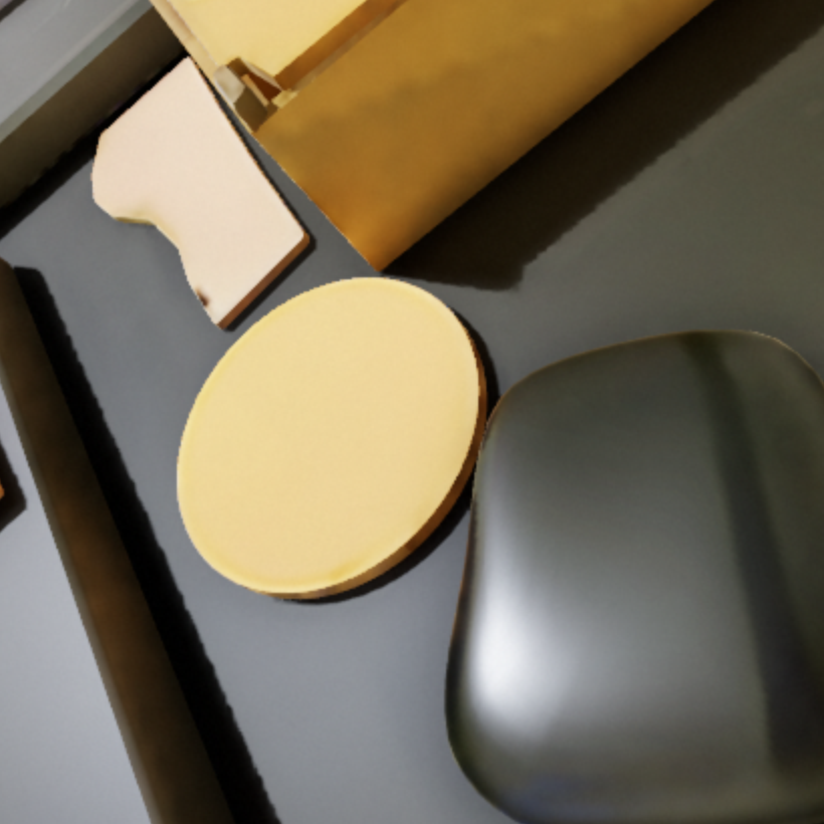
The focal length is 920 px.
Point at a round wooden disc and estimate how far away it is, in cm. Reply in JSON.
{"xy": [298, 396], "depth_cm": 15.1}
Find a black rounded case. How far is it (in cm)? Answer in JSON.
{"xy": [696, 599], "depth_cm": 9.8}
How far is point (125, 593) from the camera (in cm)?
14.3
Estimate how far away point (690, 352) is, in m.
0.113
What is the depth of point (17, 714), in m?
0.128
